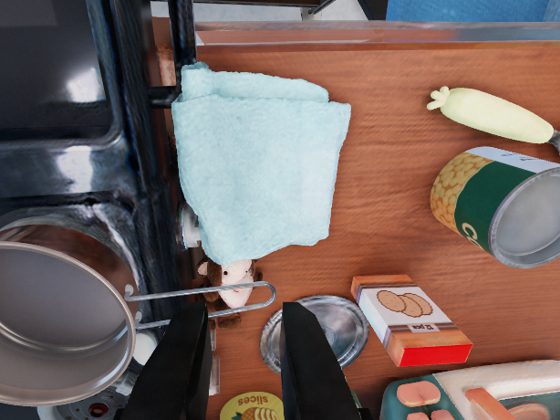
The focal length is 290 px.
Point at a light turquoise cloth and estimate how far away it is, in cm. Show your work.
Position in the image: (254, 170)
Edges: (233, 261), (267, 75)
Size in the image = sqrt((267 - 233)**2 + (261 - 75)**2) = 189 px
Actual size ~ 11.4 cm
Depth = focal length * actual size / size in the image = 290 * 11.4 / 189 = 17.5 cm
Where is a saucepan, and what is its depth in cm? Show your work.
Position in the image: (7, 288)
Edges: (59, 405), (103, 243)
Size in the image = sqrt((103 - 59)**2 + (405 - 243)**2) = 168 px
Actual size ~ 8.9 cm
Depth = focal length * actual size / size in the image = 290 * 8.9 / 168 = 15.4 cm
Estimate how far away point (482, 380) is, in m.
0.284
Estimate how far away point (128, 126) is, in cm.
14.0
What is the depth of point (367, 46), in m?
0.178
